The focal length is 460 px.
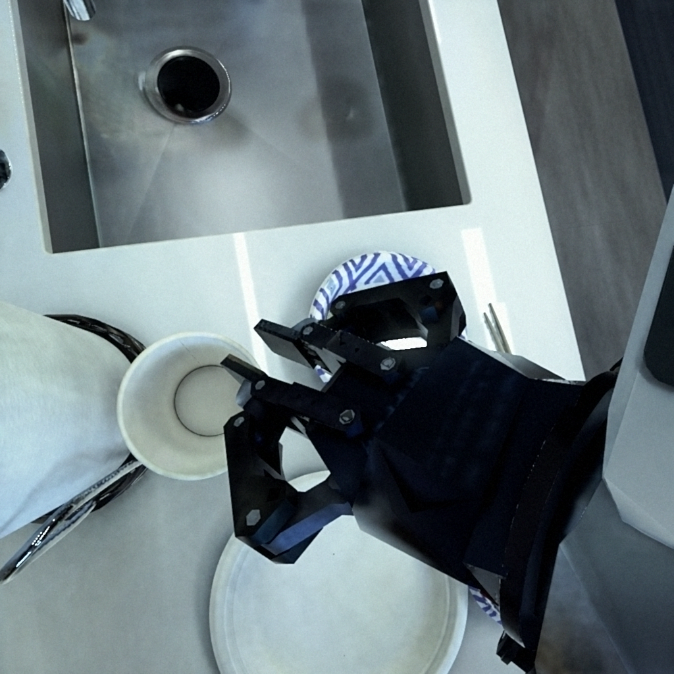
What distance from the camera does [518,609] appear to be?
10.0cm

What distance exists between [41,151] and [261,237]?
0.757 ft

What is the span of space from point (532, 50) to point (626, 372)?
1.879m

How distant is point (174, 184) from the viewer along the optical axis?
1.958 ft

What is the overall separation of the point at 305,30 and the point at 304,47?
0.027 metres

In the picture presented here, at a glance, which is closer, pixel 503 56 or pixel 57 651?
pixel 57 651

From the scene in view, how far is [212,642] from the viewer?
0.373m

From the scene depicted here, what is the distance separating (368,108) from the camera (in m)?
0.659

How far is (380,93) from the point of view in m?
0.665

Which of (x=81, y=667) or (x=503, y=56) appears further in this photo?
(x=503, y=56)

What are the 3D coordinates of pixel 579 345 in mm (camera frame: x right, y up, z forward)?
(778, -26, 1460)

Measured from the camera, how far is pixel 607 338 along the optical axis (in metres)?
1.481

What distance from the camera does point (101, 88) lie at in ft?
1.947

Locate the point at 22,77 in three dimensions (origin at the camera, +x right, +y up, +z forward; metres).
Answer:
(-0.290, 0.239, 0.420)

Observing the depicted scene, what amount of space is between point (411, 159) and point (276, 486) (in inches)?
21.98

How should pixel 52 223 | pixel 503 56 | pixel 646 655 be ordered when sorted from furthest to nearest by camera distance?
pixel 503 56 > pixel 52 223 > pixel 646 655

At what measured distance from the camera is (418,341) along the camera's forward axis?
427 mm

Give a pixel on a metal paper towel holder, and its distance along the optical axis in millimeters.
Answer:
[106, 484], 252 millimeters
